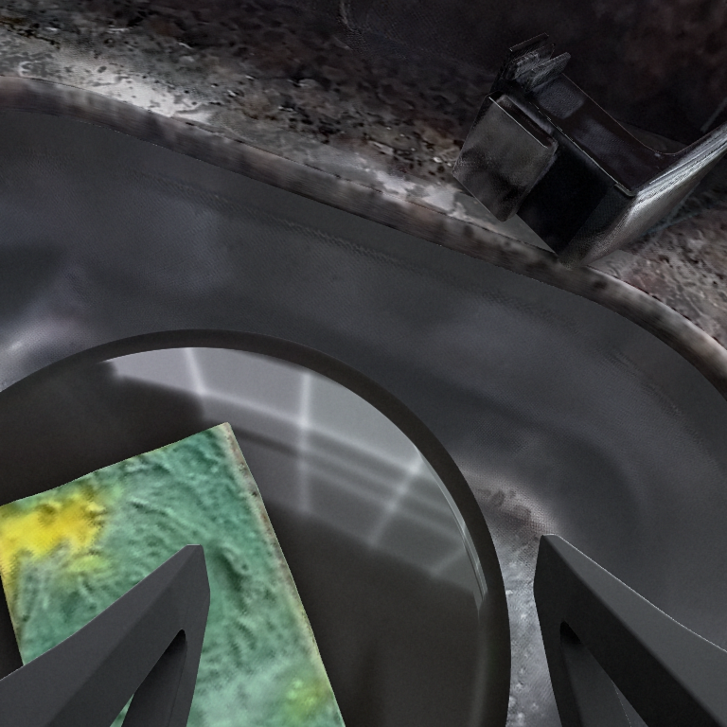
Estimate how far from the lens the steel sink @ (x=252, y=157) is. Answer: 0.234 metres.
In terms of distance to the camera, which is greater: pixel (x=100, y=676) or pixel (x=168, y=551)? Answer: Pixel (x=168, y=551).
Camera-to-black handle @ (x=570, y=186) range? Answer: 0.208 metres.
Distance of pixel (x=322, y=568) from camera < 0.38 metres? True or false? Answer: True.
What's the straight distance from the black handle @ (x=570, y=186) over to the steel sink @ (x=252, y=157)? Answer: 0.123 metres.
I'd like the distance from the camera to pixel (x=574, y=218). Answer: 0.213 metres.
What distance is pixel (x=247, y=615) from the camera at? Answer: 0.166 metres.
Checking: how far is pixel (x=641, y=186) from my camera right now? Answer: 0.195 metres.
